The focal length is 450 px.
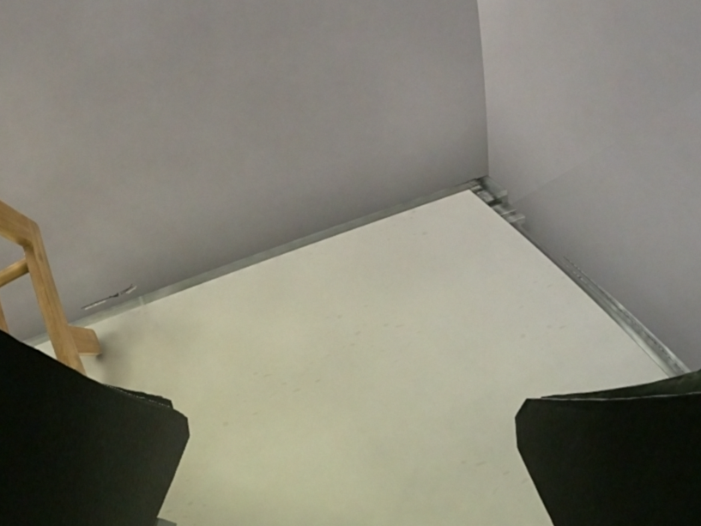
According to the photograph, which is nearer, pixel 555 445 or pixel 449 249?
pixel 555 445

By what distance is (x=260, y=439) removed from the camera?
325mm

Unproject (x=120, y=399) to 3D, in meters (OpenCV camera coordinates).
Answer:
(-0.043, 0.026, 0.075)

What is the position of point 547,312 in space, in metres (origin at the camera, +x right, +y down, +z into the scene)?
(0.172, 0.043, 0.367)

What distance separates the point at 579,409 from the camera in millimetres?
78

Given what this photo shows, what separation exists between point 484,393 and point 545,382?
0.159 feet

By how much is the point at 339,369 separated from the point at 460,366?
0.099 meters

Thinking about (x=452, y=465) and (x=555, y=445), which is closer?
(x=555, y=445)

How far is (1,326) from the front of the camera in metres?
0.248

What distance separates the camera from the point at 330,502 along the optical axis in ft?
0.905

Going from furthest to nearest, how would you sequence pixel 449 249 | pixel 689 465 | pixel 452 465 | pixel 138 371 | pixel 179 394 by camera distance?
pixel 449 249 → pixel 138 371 → pixel 179 394 → pixel 452 465 → pixel 689 465

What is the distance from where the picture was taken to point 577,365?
1.044ft

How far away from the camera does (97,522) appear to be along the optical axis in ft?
0.199

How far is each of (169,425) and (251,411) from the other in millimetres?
267

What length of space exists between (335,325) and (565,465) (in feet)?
1.087

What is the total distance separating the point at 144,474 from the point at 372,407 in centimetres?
26.6

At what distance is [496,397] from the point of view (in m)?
0.315

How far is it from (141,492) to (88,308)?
20.23 inches

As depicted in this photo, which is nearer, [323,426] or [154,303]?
[323,426]

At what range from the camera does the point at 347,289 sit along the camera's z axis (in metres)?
0.442

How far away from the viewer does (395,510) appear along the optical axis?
0.865 feet

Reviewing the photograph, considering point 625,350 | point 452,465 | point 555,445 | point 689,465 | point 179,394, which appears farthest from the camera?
point 179,394

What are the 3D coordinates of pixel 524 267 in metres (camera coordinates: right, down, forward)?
(0.169, 0.004, 0.416)
